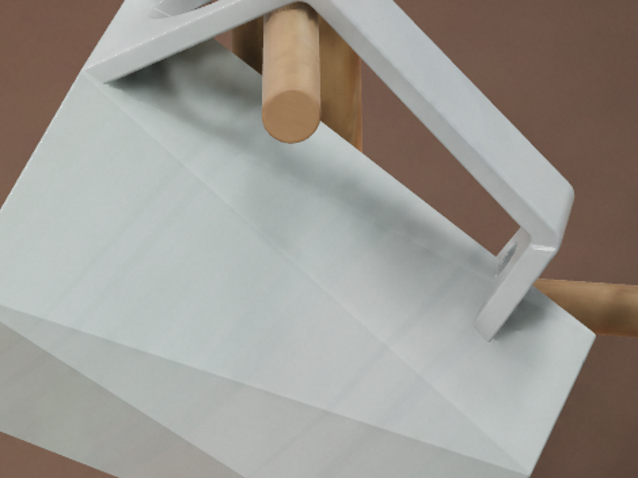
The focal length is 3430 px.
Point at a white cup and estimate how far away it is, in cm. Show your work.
Location: (178, 361)
Opposite edges: (33, 152), (582, 366)
Span in pixels = √((582 - 33)² + (366 - 152)²) = 589 px
Real span ≈ 10.7 cm
Distance from the camera = focal length · real span / span in pixels = 3430 · 10.7 / 589 = 62.3 cm
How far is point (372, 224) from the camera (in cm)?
61.3
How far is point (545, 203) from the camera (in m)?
0.61
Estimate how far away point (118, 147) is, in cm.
60.3
